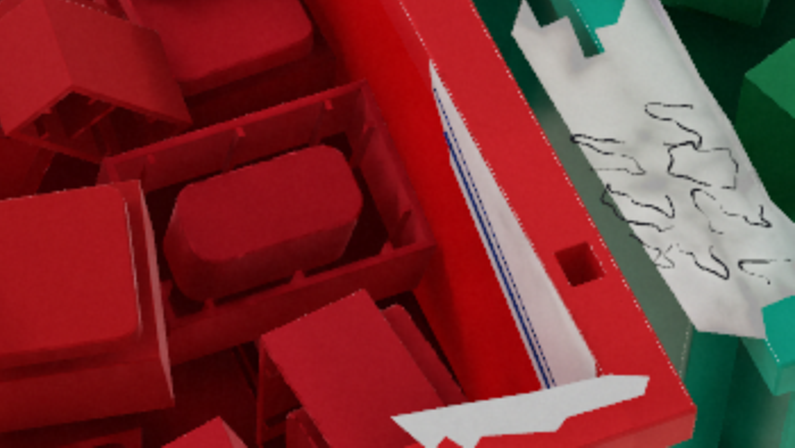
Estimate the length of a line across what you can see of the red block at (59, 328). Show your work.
Real span ≈ 3.6 cm
Opposite edges: (40, 193), (73, 420)
Span in the image = √((73 − 40)² + (420 − 193)²) = 229 px
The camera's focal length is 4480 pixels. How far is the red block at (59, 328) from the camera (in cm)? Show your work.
Depth = focal length × real span ÷ span in the image = 4480 × 3.6 ÷ 229 = 70.4 cm
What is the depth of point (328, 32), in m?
0.745
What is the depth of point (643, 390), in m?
0.655
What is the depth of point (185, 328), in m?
0.709
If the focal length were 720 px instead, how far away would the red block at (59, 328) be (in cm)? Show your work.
Depth = focal length × real span ÷ span in the image = 720 × 3.6 ÷ 229 = 11.3 cm
